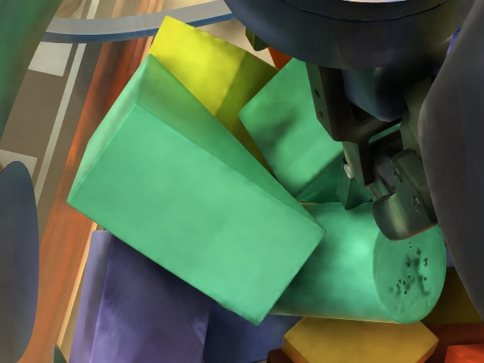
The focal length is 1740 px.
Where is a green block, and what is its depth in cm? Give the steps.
Position in the image: (226, 236)
Edge pixels: (100, 122), (304, 262)
Span in pixels = sqrt((304 - 100)**2 + (262 - 122)**2) = 247 px
Physical span ~ 8.0 cm
Distance from the camera = focal length * physical span / span in pixels = 1740 * 8.0 / 247 = 56.4 cm
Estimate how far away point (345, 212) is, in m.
0.55
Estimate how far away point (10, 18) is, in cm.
50.9
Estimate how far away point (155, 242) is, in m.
0.53
